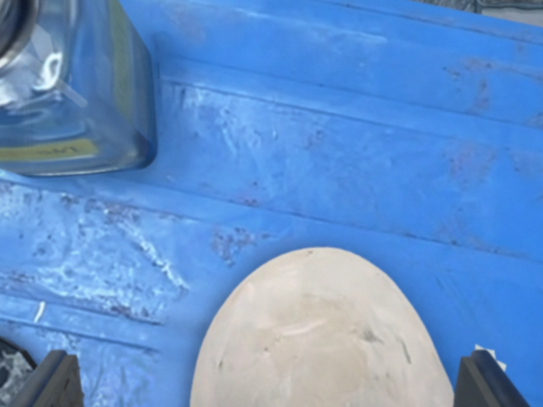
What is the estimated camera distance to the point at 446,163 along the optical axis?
0.211 meters

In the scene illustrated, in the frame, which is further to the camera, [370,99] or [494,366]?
[370,99]

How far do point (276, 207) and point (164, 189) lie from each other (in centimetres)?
4.5

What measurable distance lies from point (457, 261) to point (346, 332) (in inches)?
2.06

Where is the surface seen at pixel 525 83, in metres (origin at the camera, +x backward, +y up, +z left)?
(-0.214, 0.049, -0.104)

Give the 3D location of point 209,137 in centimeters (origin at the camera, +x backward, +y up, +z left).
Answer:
(-21.2, 2.7, 2.5)

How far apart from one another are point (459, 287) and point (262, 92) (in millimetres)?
110

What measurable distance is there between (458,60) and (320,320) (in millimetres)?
119

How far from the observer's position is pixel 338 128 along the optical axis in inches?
8.35

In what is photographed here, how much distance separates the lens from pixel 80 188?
0.210m

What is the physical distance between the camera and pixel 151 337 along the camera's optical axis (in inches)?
8.04

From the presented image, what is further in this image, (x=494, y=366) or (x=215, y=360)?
(x=215, y=360)

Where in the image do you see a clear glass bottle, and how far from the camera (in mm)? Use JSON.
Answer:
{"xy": [94, 94], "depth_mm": 133}

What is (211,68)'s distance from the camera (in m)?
0.214

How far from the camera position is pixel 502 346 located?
204mm

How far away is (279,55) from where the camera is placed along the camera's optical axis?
0.215m

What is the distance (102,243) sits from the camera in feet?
0.681
